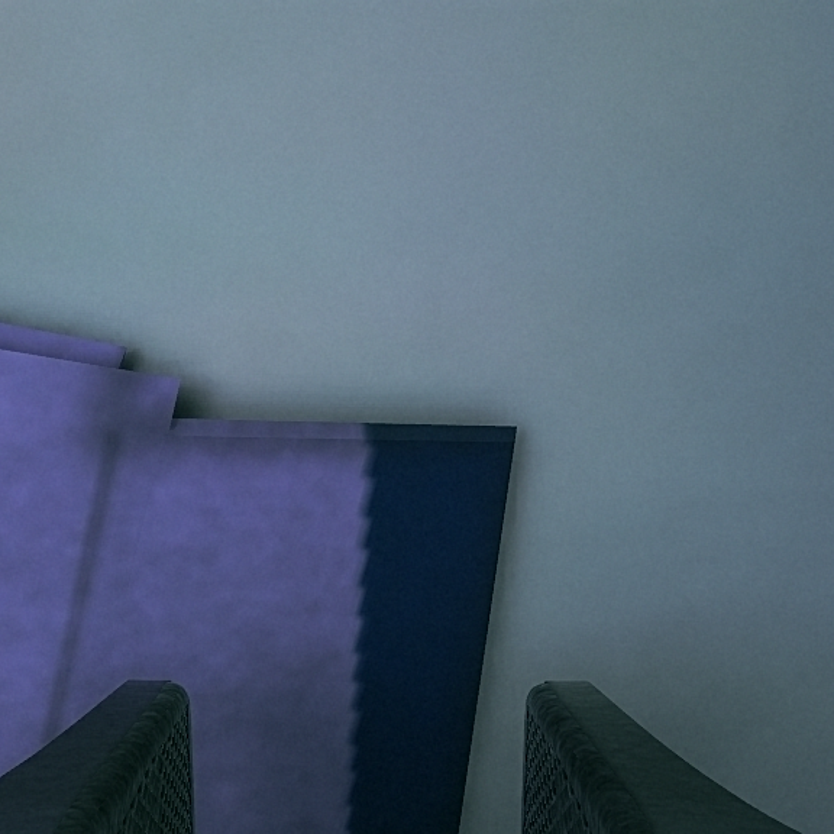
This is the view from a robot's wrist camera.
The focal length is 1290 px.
<question>whats the distance to pixel x=579, y=54 from the gripper fingers
A) 118 millimeters
B) 81 millimeters</question>
<answer>B</answer>
<question>Do we move right or left to line up with pixel x=2, y=196?
A) right
B) left</question>
<answer>B</answer>
<question>What planar nudge makes the fingers point straight at pixel x=697, y=469?
A) left: 43 millimeters, up: 21 millimeters
B) left: 43 millimeters, down: 21 millimeters
C) right: 43 millimeters, up: 21 millimeters
D) right: 43 millimeters, down: 21 millimeters</question>
<answer>C</answer>
